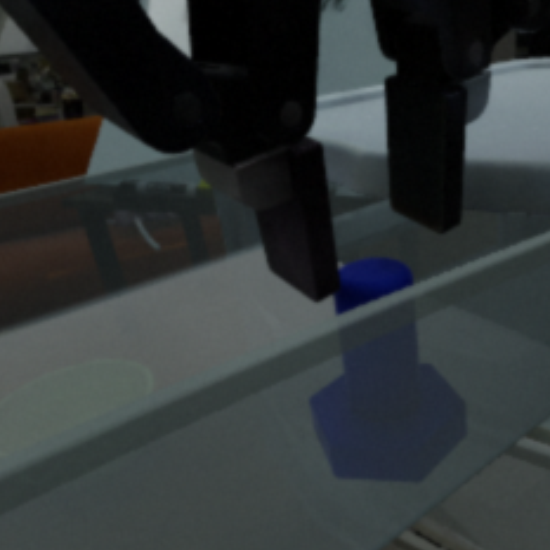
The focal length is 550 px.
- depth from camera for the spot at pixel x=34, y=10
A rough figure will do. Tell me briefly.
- Maybe 8 centimeters.
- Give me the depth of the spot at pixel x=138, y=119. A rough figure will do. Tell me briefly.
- It's about 9 centimeters away.
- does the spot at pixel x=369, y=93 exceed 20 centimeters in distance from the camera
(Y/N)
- Y
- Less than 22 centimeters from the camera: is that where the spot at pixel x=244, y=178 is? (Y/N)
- Y
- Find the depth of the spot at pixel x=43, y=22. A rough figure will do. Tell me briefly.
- Around 8 centimeters.
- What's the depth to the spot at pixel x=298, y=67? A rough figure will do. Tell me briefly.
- Roughly 10 centimeters.
